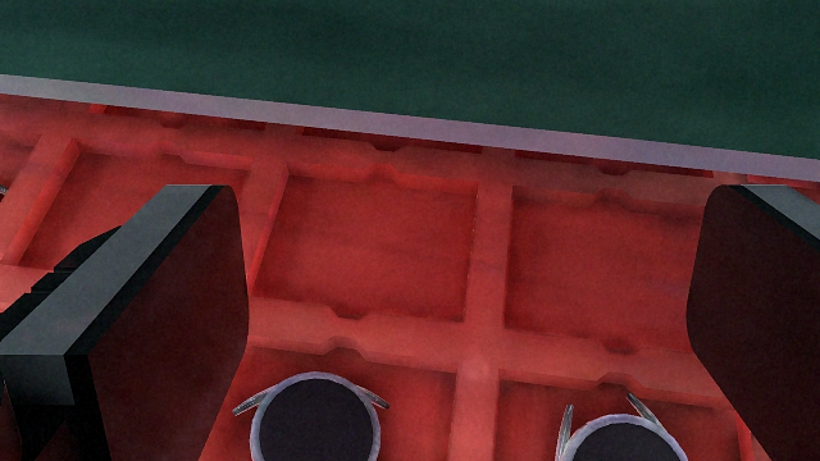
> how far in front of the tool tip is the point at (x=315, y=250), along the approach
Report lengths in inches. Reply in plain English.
For the fingertips to be even with the point at (x=315, y=250), the arm must advance 8 inches.
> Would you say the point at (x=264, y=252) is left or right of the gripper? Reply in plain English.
Relative to my fingers, the point at (x=264, y=252) is on my left.
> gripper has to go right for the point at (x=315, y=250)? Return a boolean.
False
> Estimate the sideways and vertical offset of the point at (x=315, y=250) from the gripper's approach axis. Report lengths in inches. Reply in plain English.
The in-plane displacement from the gripper axis to the point at (x=315, y=250) amounts to 2 inches left and 4 inches down.
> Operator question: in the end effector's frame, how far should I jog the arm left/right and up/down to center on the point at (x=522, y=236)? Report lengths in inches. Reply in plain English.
The in-plane displacement from the gripper axis to the point at (x=522, y=236) amounts to 2 inches right and 3 inches down.
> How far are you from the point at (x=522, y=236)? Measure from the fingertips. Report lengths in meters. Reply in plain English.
The Euclidean distance from the gripper fingertips to the point at (x=522, y=236) is 0.23 meters.
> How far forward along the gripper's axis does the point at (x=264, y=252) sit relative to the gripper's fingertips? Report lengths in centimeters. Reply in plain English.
The forward offset of the point at (x=264, y=252) from the gripper's fingertips along the tool axis is 20 centimeters.
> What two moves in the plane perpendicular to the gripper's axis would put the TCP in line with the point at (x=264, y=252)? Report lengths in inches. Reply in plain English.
The in-plane displacement from the gripper axis to the point at (x=264, y=252) amounts to 3 inches left and 4 inches down.
